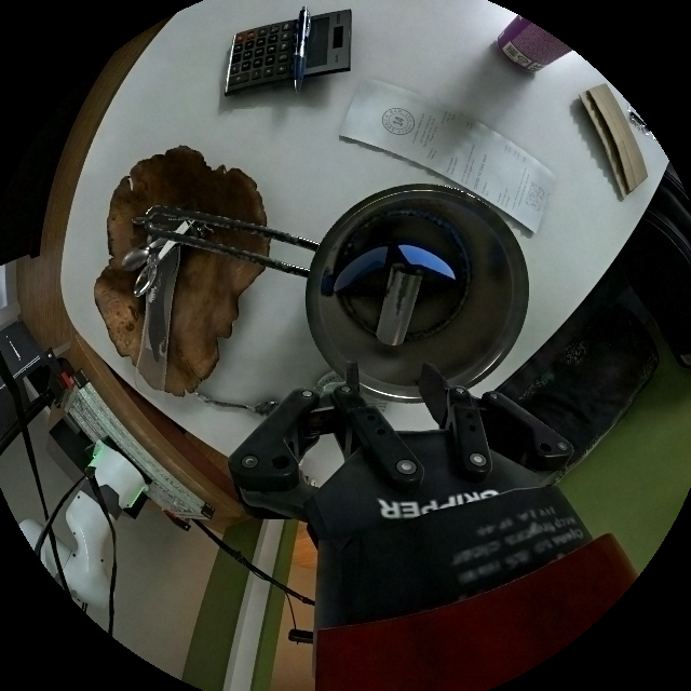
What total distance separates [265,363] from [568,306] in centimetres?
43.3

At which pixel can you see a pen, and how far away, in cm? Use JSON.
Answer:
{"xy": [299, 68], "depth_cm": 14.1}

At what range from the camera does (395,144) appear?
200 millimetres

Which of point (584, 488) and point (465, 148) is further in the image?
point (584, 488)

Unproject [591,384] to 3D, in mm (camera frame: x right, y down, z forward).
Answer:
(616, 99, 431)

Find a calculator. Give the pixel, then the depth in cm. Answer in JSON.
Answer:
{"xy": [245, 75], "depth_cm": 14.8}

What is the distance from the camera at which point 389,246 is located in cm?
23.5

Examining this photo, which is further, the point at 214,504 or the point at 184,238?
the point at 214,504

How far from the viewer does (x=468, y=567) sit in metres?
0.026

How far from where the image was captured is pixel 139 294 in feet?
0.798

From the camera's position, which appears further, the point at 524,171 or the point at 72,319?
the point at 72,319

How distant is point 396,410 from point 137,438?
59.2 centimetres

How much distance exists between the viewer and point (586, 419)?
16.65 inches

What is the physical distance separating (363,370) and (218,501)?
1.956 feet

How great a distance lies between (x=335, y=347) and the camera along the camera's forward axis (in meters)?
0.208

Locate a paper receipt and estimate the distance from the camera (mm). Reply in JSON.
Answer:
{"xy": [462, 159], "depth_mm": 200}

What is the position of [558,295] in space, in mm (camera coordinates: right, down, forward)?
(286, -67, 258)

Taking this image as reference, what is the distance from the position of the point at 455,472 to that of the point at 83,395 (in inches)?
26.71

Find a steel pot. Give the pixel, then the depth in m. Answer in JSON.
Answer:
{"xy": [445, 226], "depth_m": 0.234}

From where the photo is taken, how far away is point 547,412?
52.1 cm

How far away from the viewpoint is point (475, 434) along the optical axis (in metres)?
0.083
